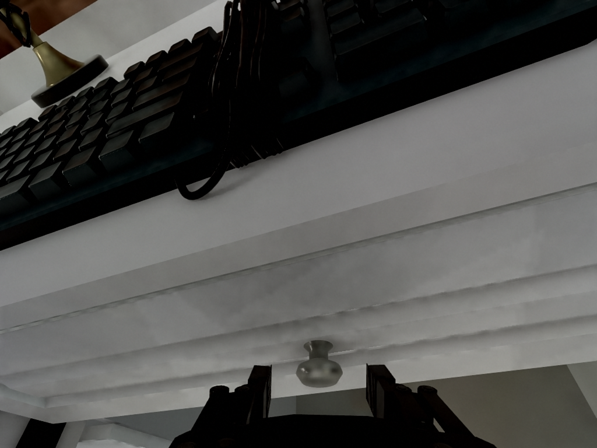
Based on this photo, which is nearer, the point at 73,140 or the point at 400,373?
the point at 73,140

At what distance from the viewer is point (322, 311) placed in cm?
14.4

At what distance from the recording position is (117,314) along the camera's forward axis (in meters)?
0.148

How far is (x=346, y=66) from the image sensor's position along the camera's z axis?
0.118m

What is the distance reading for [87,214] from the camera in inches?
6.26

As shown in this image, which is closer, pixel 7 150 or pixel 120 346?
pixel 120 346

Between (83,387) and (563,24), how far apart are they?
12.58 inches

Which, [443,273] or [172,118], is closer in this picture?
[443,273]

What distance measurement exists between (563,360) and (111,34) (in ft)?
2.552

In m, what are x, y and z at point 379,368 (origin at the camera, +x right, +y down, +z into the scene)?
(0.038, 0.067, 0.149)

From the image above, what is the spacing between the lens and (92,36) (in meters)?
0.599

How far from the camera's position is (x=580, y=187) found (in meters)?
0.093

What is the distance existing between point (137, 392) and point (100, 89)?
0.222 metres

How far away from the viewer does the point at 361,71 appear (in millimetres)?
118

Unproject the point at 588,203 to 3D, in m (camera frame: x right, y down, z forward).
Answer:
(0.087, -0.006, 0.096)

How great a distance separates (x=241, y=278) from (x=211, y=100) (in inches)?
2.81

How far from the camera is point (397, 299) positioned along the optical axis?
0.446 feet
